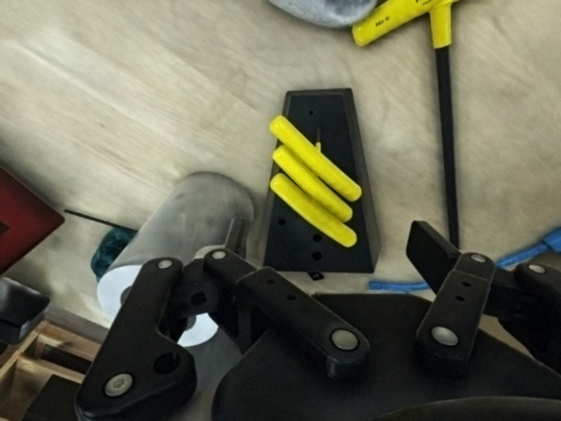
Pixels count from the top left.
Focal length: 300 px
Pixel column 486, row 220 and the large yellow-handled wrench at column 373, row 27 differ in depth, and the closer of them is the large yellow-handled wrench at column 373, row 27.
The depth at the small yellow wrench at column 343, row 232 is 0.216 m.
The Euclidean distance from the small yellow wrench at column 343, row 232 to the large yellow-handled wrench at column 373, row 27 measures 0.162 m.
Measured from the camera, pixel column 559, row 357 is 0.094 m away.
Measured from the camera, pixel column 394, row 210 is 0.341 m away.
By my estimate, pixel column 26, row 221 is 0.333 m from the camera.
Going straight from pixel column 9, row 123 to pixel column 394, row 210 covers 0.441 m.
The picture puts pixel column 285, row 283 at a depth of 0.089 m.
